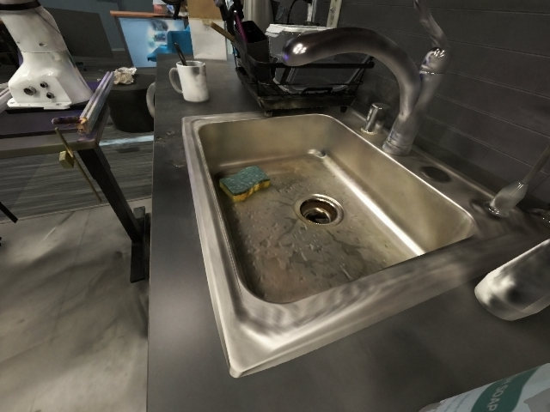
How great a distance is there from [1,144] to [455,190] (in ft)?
3.377

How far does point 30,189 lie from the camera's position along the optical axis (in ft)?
5.237

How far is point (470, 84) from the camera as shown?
445mm

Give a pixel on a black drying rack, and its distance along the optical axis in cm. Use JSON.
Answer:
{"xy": [290, 99], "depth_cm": 54.5}

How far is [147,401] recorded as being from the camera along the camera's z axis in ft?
0.544

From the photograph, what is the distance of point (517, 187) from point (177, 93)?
2.651 ft

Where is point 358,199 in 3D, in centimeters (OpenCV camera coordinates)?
(21.0, -1.6, 55.9)

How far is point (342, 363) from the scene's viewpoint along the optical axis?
191 mm

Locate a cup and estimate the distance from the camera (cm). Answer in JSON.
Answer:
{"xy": [192, 81], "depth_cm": 59.3}

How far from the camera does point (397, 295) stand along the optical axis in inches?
9.23

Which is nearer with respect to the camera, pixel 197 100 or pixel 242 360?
pixel 242 360

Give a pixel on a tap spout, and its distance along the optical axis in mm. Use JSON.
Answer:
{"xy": [358, 36], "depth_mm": 315}

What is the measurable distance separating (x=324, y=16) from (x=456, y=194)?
0.800 m

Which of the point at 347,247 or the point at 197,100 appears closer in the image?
the point at 347,247

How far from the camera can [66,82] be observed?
68.7cm

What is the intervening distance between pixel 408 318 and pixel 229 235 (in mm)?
324

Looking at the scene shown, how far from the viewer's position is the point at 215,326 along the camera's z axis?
206mm

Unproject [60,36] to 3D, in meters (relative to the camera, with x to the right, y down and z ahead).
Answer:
(-0.630, -0.499, 0.655)

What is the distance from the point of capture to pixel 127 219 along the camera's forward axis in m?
1.134

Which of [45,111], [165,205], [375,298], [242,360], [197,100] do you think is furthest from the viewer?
[45,111]
